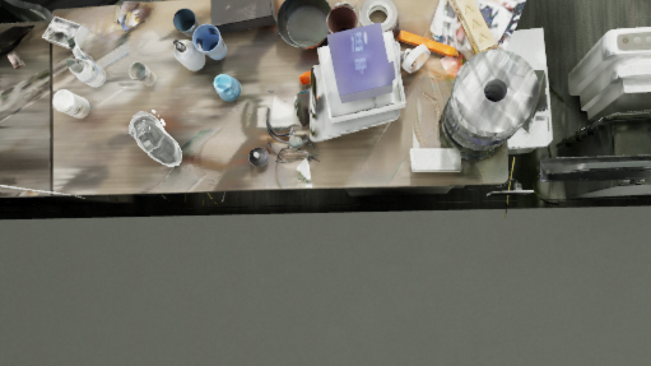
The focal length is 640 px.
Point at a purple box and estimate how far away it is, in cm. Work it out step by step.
Pixel: (358, 60)
Edges: (354, 28), (370, 96)
Apparent span = √((370 - 354)² + (96 - 28)²) = 70 px
Actual span ≈ 18.9 cm
Distance = focal length × actual span / apparent span = 640 × 18.9 / 70 = 172.8 cm
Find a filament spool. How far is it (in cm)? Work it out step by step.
Pixel: (487, 116)
Edges: (461, 124), (526, 60)
Apparent span = √((526 - 461)² + (124 - 60)²) = 91 px
Actual span ≈ 21.0 cm
Distance = focal length × actual span / apparent span = 640 × 21.0 / 91 = 147.7 cm
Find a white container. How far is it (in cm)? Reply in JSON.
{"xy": [324, 128], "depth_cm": 192.5}
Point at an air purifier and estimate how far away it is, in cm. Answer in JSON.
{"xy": [647, 51], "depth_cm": 212.8}
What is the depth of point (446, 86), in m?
1.944
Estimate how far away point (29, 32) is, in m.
2.132
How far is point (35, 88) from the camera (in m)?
2.124
